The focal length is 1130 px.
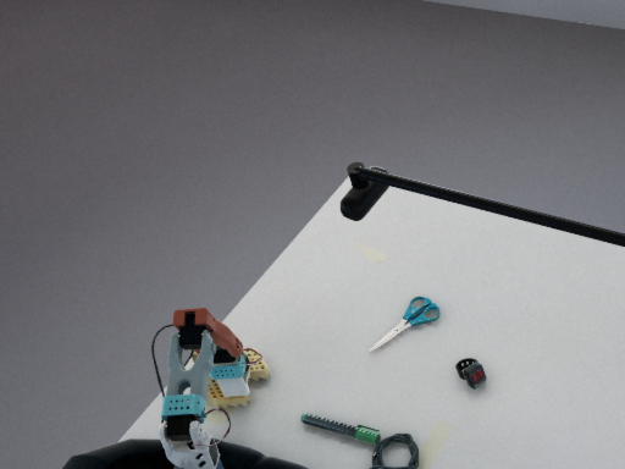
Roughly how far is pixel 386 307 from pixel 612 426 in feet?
1.388

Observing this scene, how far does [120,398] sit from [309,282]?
1.139m

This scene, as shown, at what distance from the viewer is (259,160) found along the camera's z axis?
11.295ft

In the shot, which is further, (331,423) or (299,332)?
(299,332)

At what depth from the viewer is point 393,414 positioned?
5.386ft

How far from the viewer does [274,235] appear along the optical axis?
317.1cm

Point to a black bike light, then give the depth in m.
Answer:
(477, 371), 1.622 m

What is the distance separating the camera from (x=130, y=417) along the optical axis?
281.0 centimetres

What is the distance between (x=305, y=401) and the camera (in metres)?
1.704

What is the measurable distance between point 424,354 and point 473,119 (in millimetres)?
1717

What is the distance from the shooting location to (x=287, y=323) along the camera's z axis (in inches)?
72.23

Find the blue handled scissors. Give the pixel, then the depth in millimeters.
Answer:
(397, 331), 1750 millimeters

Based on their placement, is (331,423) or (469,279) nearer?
(331,423)

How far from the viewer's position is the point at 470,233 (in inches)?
73.77

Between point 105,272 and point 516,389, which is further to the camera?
point 105,272

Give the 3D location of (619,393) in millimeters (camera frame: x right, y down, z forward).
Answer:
(426, 221, 1565)

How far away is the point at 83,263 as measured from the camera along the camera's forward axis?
10.839 ft

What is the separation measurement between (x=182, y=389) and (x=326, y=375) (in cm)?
29.3

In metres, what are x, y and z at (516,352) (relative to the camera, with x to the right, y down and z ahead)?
(0.302, 0.174, 1.666)

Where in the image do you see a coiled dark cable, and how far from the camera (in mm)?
(405, 440), 1591 mm
